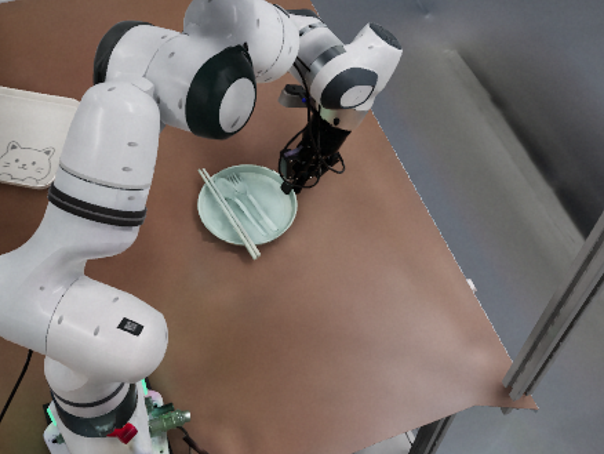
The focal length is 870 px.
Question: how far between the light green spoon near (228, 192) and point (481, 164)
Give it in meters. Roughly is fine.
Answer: 1.2

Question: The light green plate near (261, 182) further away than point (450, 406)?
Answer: yes

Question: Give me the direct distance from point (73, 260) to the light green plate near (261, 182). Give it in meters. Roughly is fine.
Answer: 0.7

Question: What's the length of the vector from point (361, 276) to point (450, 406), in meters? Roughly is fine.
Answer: 0.3

